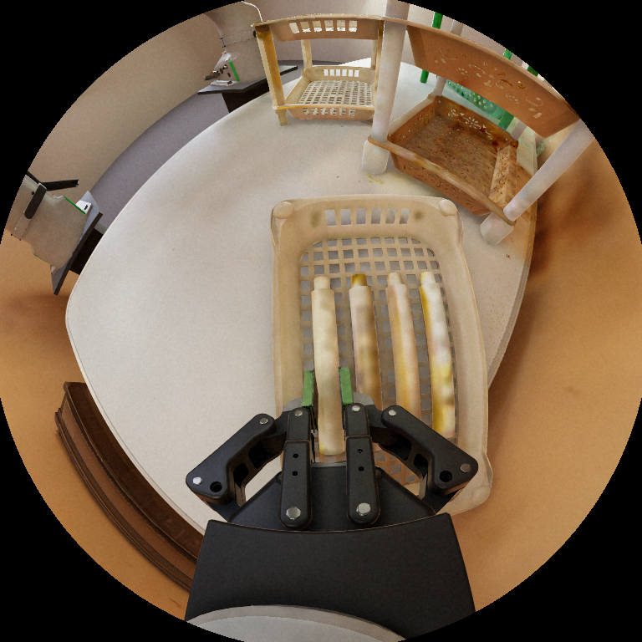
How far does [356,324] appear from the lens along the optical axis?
0.579 feet

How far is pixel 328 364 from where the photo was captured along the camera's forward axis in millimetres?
168

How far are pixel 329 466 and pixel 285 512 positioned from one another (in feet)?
0.10

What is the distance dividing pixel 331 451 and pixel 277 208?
7.91 inches

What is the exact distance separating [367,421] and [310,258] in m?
0.15

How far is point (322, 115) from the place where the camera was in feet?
0.84

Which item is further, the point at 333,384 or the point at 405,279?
the point at 405,279

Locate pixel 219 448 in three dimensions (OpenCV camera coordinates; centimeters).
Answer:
(-5.0, 6.2, 9.1)

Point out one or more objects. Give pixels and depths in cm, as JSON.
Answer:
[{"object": "cream leg", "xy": [406, 359], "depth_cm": 16.5}, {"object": "cream shelf rack", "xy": [298, 89], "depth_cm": 28.3}]

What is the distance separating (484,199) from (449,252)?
7.9 centimetres

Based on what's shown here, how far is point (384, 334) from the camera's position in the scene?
19.0 centimetres

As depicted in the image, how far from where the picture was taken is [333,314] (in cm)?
18.0

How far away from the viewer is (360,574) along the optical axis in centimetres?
2.0

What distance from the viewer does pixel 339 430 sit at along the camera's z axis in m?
0.16

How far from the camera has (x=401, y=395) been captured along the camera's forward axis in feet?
0.53

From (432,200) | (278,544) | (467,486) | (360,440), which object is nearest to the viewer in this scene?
(278,544)

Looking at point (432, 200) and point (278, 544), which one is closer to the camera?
point (278, 544)

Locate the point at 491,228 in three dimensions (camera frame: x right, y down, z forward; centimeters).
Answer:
(18.9, -10.3, 18.8)
